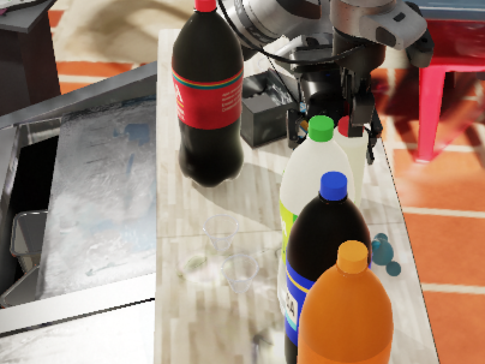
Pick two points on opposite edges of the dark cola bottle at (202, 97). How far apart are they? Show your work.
Actual span ≈ 9.5 cm
Opposite edges: (176, 99), (241, 95)
Span in pixels = √((241 − 176)² + (99 − 95)²) = 65 px
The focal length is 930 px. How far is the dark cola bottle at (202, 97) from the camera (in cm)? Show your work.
Distance from the camera = focal length × actual span ÷ span in pixels = 930 × 9.5 ÷ 65 = 135.9 cm
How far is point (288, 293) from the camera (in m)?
1.104
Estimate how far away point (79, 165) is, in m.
1.717
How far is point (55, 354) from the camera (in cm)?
138.7
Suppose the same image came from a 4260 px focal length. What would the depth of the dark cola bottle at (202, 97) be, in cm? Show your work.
Distance from the camera = focal length × actual span ÷ span in pixels = 4260 × 9.5 ÷ 65 = 622.6 cm
